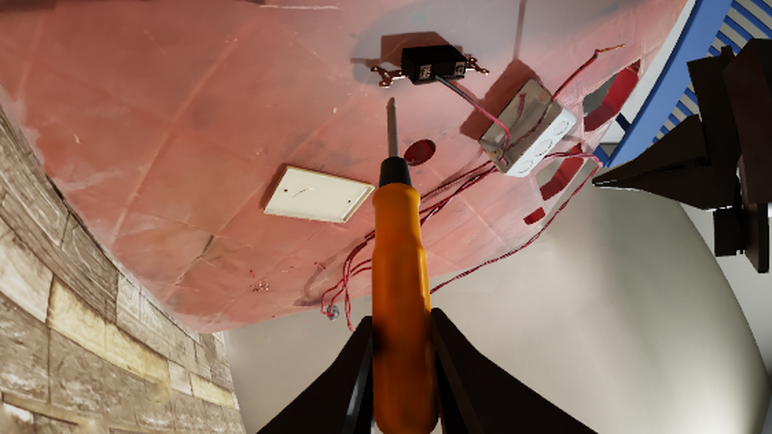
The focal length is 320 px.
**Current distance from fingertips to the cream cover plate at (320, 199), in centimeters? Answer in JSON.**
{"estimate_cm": 27.7}

